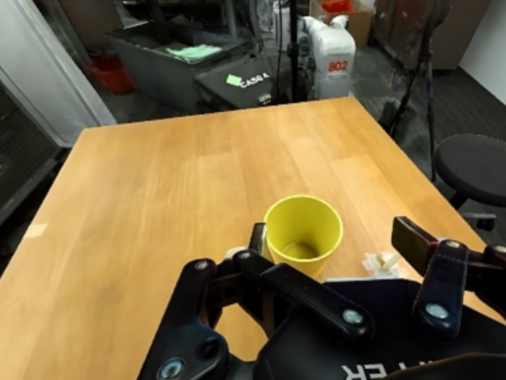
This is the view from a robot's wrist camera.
how much to move the arm left or right and up or down so it lines up with pixel column 355, row 151
(Unit: inches) Just the number. Use signs: + is left and down.
[-4.3, -0.7]

Pixel column 142, row 203 right of the gripper?
No

Approach-axis distance from fingertips to pixel column 325, row 112, please. (Unit: inches) Just the number.
15.7

Pixel column 355, row 151: how far in front of the fingers, along the direction the hand points in inches? Just the number.
11.0

